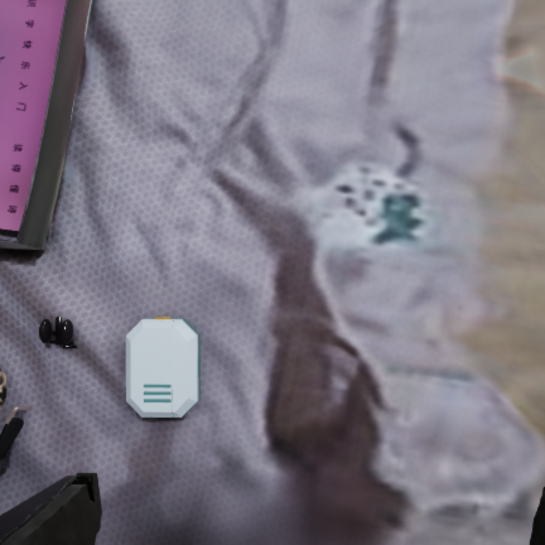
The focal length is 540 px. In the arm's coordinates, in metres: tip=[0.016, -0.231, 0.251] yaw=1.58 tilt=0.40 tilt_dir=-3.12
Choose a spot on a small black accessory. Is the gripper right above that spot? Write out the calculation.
Small black accessory: at (62, 334)
Going straight down, the gripper lands at: (311, 340)
Gap right in the picture ≈ -0.155 m
Gap up in the picture ≈ 0.002 m
Picture right, in the arm's axes = (cos(yaw), sin(yaw)) = (cos(1.58), sin(1.58)) = (-0.009, 1.000)
Picture up, in the arm's axes = (-sin(yaw), cos(yaw)) = (-1.000, -0.009)
Move = gap right × picture right + gap up × picture up = -0.155 × (-0.009, 1.000) + 0.002 × (-1.000, -0.009) = (-0.001, -0.155) m
Goal = tip + move = (0.016, -0.231) + (-0.001, -0.155) = (0.015, -0.386) m
Distance to move = √((-0.001)² + (-0.155)²) = 0.155 m
Lined up (within 0.02 m)? 0.155 ≥ 0.02, so no
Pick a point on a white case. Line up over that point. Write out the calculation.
White case: at (153, 370)
Going straight down, the gripper lands at: (311, 340)
Gap right in the picture ≈ -0.097 m
Gap up in the picture ≈ -0.018 m
Picture right, in the arm's axes = (cos(yaw), sin(yaw)) = (cos(1.58), sin(1.58)) = (-0.009, 1.000)
Picture up, in the arm's axes = (-sin(yaw), cos(yaw)) = (-1.000, -0.009)
Move = gap right × picture right + gap up × picture up = -0.097 × (-0.009, 1.000) + (-0.018) × (-1.000, -0.009) = (0.019, -0.097) m
Goal = tip + move = (0.016, -0.231) + (0.019, -0.097) = (0.035, -0.328) m
Distance to move = √(0.019² + (-0.097)²) = 0.099 m
Lined up before moving (within 0.02 m)? 0.099 ≥ 0.02, so no
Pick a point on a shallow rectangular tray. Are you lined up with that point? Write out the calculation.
Shallow rectangular tray: at (56, 116)
Going straight down, the gripper lands at: (311, 340)
Gap right in the picture ≈ -0.159 m
Gap up in the picture ≈ 0.138 m
Picture right, in the arm's axes = (cos(yaw), sin(yaw)) = (cos(1.58), sin(1.58)) = (-0.009, 1.000)
Picture up, in the arm's axes = (-sin(yaw), cos(yaw)) = (-1.000, -0.009)
Move = gap right × picture right + gap up × picture up = -0.159 × (-0.009, 1.000) + 0.138 × (-1.000, -0.009) = (-0.137, -0.160) m
Goal = tip + move = (0.016, -0.231) + (-0.137, -0.160) = (-0.121, -0.391) m
Distance to move = √((-0.137)² + (-0.160)²) = 0.211 m
Lined up (within 0.02 m)? 0.211 ≥ 0.02, so no
